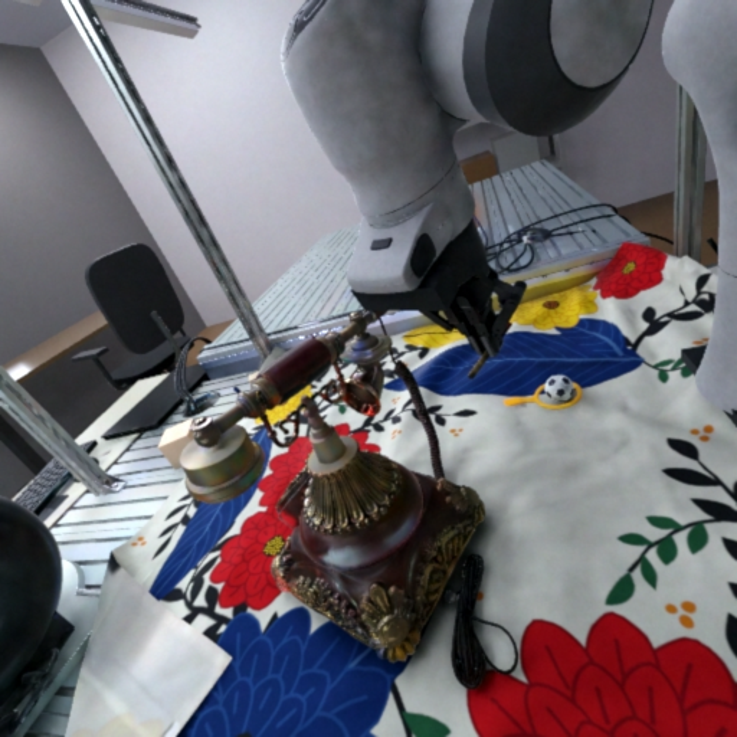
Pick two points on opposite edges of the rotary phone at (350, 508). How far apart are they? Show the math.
Real size ≈ 18.4 cm
Endpoints: (273, 576), (401, 464)
Size in pixels = √((401 - 273)² + (576 - 464)²) = 170 px
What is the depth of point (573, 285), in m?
0.805
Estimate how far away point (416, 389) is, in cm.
48.9
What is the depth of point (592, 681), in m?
0.305
